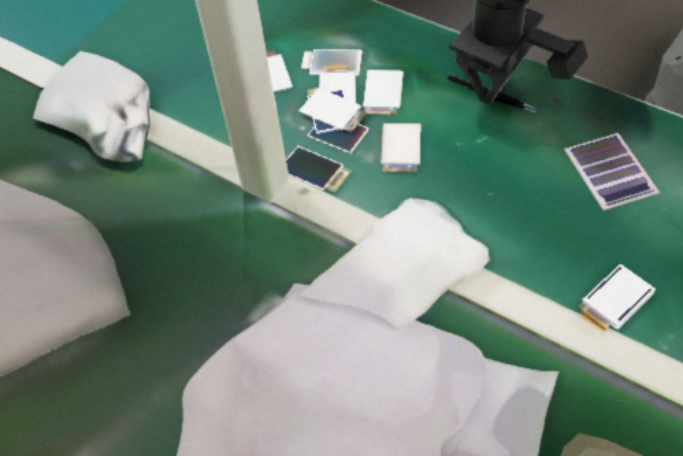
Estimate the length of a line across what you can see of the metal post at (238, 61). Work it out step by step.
Actual span: about 5.6 cm
Edge pixels: (212, 68), (266, 54)
Span in the image = sqrt((266 - 212)^2 + (68 - 54)^2) = 56 px
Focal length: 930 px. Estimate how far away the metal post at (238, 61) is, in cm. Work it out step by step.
Depth = focal length * actual span / span in the image = 930 * 5.6 / 56 = 93.0 cm
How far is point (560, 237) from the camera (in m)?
1.025
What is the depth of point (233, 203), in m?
1.091
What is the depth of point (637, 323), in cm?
95.4
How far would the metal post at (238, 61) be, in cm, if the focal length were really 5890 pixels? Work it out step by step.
Depth = focal length * actual span / span in the image = 5890 * 5.6 / 56 = 589.0 cm
